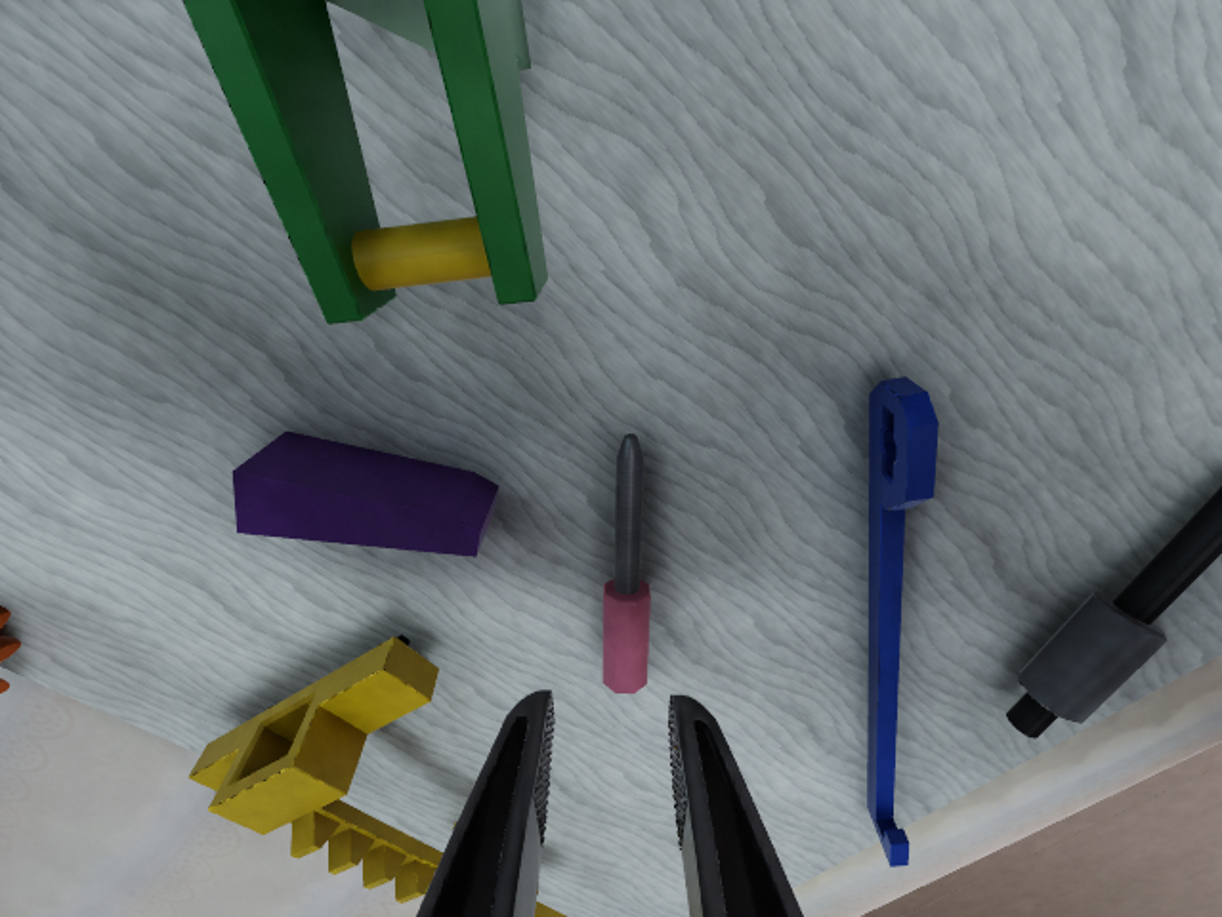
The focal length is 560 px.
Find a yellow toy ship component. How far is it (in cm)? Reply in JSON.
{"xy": [281, 780], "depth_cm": 14.3}
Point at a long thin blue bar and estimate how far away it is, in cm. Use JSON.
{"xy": [915, 436], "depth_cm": 11.5}
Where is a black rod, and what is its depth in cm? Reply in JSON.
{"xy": [1081, 673], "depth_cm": 15.1}
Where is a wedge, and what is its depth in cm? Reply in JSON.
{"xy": [401, 503], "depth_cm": 12.6}
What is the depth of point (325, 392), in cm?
13.6
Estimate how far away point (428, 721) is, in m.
0.189
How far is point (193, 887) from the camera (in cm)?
24.9
